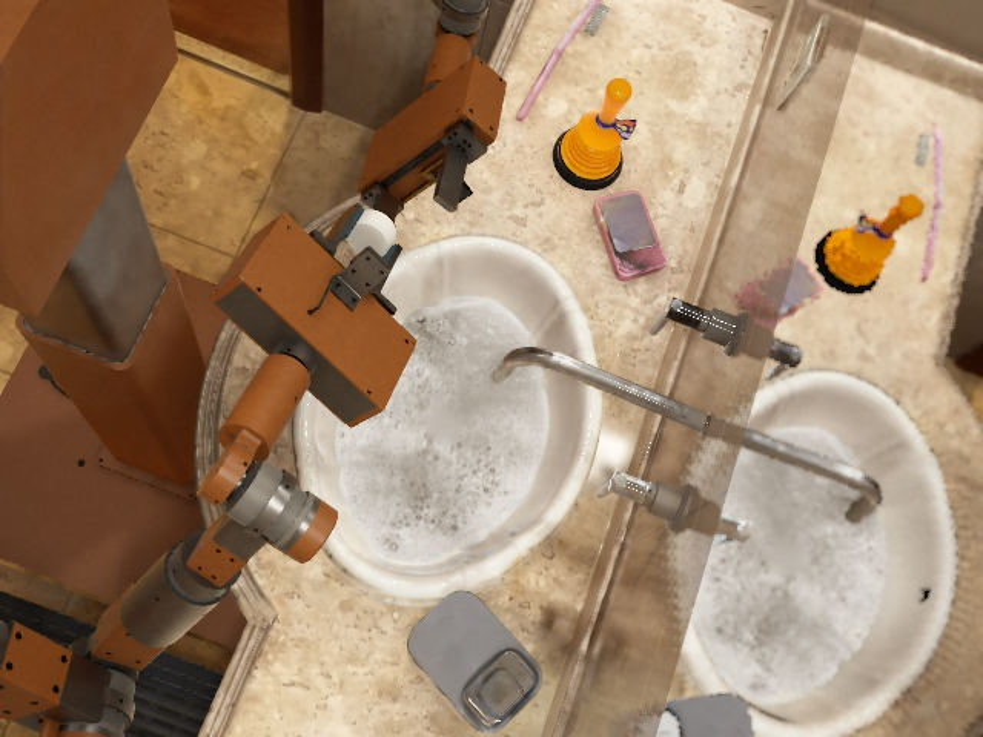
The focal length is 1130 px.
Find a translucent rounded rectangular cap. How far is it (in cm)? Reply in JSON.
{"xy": [509, 677], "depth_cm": 117.9}
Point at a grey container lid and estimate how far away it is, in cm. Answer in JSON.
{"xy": [467, 641], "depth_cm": 120.3}
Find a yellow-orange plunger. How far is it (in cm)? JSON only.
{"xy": [598, 149], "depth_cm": 148.6}
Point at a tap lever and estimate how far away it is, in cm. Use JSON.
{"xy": [673, 307], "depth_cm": 116.4}
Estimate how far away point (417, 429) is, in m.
1.495
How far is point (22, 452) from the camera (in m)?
1.859
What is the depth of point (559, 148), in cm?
154.6
